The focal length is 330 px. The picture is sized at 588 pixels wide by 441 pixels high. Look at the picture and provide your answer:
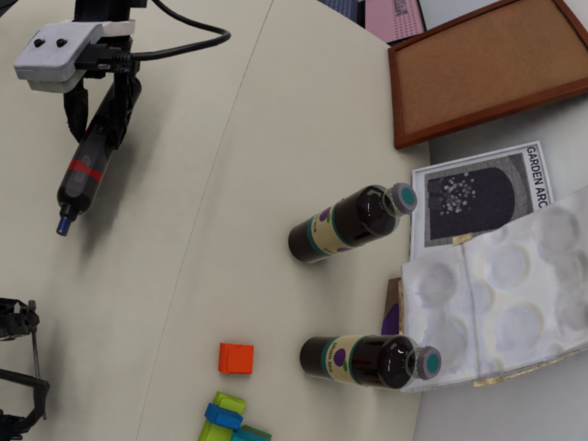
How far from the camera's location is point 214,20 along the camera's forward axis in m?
0.471

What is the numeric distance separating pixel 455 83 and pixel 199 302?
0.558 metres

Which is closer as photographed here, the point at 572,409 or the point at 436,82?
the point at 572,409

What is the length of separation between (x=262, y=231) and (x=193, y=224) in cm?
8.5

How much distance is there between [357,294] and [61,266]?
368 millimetres

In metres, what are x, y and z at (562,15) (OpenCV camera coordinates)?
(0.509, -0.363, 0.394)

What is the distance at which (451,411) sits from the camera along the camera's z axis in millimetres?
418

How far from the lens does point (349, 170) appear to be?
50.8 cm

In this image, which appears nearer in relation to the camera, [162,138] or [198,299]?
[198,299]

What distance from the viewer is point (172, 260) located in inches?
13.38

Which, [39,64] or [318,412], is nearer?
[39,64]

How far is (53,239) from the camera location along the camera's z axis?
0.280 metres

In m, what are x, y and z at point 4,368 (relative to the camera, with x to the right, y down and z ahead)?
(-0.277, 0.151, 0.217)

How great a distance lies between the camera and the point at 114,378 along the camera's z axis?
27.4cm

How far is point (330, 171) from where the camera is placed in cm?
48.7

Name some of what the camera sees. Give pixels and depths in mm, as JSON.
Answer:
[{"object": "brown framed cork board", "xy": [498, 82], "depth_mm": 468}, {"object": "bottle", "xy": [367, 211], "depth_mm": 295}, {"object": "white textured panel", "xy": [536, 303], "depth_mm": 287}, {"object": "toy block", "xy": [221, 412], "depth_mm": 291}]

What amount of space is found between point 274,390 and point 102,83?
1.413 feet

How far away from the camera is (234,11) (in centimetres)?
50.0
